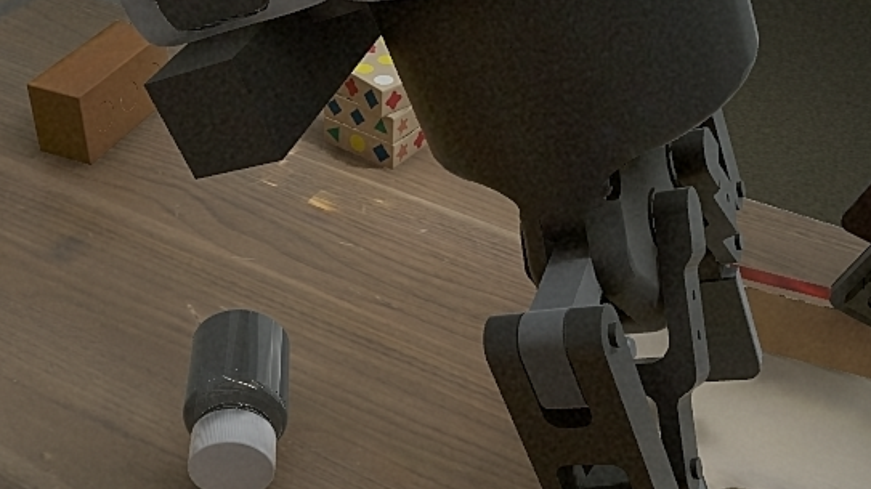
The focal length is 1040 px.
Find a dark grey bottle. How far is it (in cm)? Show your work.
Position in the image: (231, 369)
Edge pixels: (189, 370), (288, 377)
Size in pixels = √((288 − 189)² + (377 − 370)²) = 99 px
Real size ≈ 4.5 cm
Depth = focal length × real size / size in pixels = 1040 × 4.5 / 99 = 47.3 cm
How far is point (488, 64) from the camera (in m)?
0.203
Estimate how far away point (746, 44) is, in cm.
21.1
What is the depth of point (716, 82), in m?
0.206
